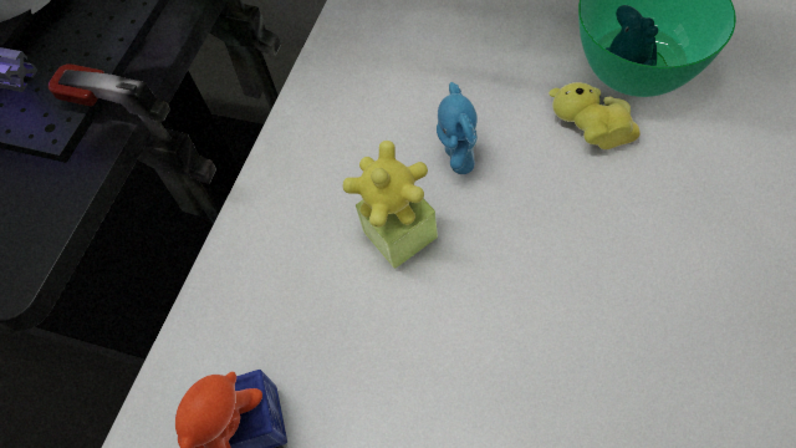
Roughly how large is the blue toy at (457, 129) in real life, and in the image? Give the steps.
True size ≈ 8.7 cm
Edges: (457, 84), (457, 172)
Size in pixels = 172 - 84 = 88 px
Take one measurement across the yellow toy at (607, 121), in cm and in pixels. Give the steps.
True size ≈ 9.5 cm
Edges: (553, 98), (639, 135)
Size in pixels = √((639 - 553)² + (135 - 98)²) = 94 px
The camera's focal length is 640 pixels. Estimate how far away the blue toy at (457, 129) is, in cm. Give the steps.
Depth = focal length × true size / size in pixels = 640 × 8.7 / 88 = 63.3 cm
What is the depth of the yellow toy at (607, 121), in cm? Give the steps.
Depth = focal length × true size / size in pixels = 640 × 9.5 / 94 = 64.7 cm
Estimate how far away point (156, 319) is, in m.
1.068
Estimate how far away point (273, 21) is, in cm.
157.4
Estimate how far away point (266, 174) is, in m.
0.692
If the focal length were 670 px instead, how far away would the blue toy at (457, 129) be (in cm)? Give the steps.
Depth = focal length × true size / size in pixels = 670 × 8.7 / 88 = 66.2 cm
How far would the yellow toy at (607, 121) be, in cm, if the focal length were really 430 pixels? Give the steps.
Depth = focal length × true size / size in pixels = 430 × 9.5 / 94 = 43.5 cm
